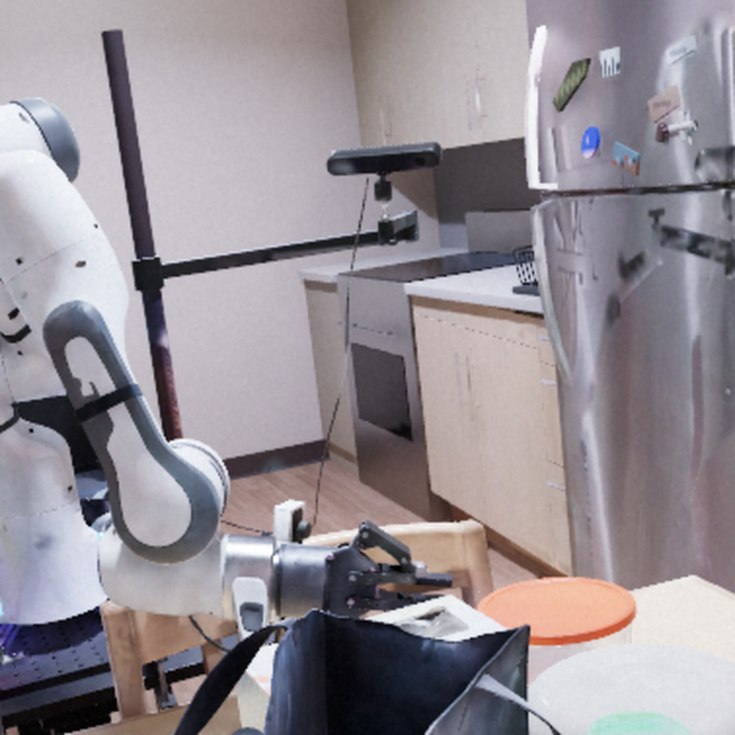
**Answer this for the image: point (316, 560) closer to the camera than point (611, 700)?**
nope

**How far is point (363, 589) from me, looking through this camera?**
117.4 centimeters

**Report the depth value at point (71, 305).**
108.0 centimeters

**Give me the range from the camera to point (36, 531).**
145.2 centimeters

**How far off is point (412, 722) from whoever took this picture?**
73.4 centimeters

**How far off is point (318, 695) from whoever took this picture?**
75.0 centimeters

